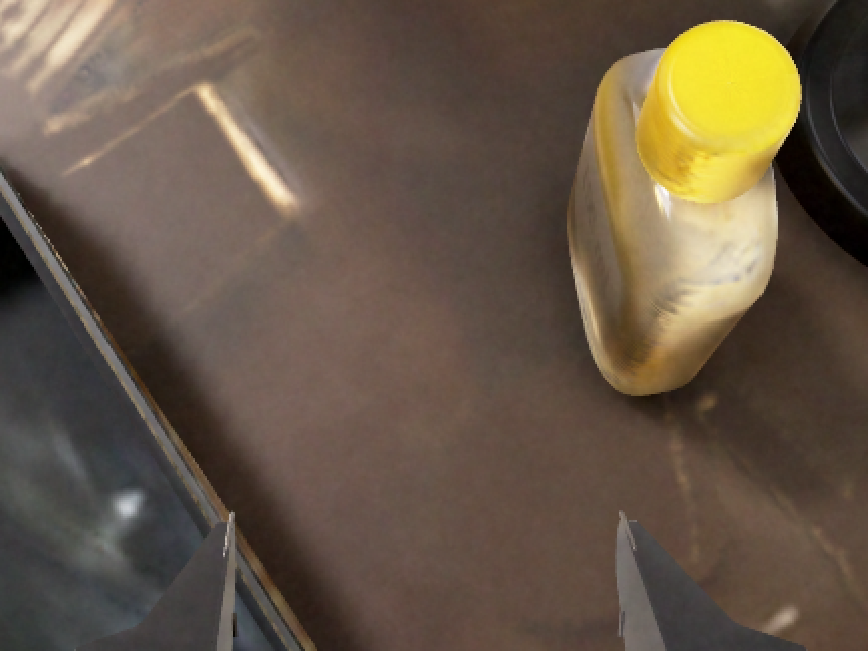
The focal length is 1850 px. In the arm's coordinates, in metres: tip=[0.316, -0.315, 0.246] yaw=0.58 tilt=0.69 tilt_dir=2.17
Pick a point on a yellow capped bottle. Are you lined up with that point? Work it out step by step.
Yellow capped bottle: at (625, 238)
Going straight down, the gripper lands at: (401, 648)
Gap right in the image ≈ 0.039 m
Gap up in the image ≈ 0.067 m
Image right, in the arm's axes = (cos(yaw), sin(yaw)) = (cos(0.58), sin(0.58)) = (0.836, 0.548)
Image up, in the arm's axes = (-sin(yaw), cos(yaw)) = (-0.548, 0.836)
Move = gap right × image right + gap up × image up = 0.039 × (0.836, 0.548) + 0.067 × (-0.548, 0.836) = (-0.004, 0.077) m
New position = tip + move = (0.316, -0.315) + (-0.004, 0.077) = (0.312, -0.238) m
Distance to move = √((-0.004)² + 0.077²) = 0.077 m
Lined up (within 0.02 m)? 0.077 ≥ 0.02, so no
